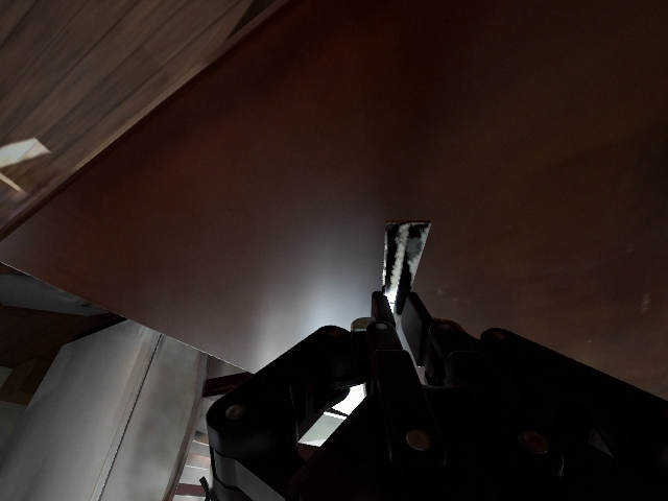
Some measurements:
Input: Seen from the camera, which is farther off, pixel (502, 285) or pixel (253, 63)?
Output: Pixel (502, 285).
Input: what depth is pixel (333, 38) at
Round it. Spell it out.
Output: Four inches.
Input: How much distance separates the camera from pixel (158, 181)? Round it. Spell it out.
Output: Six inches.
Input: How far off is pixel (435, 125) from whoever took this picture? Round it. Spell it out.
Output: Five inches.
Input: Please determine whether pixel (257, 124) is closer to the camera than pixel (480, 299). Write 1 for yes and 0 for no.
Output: 1
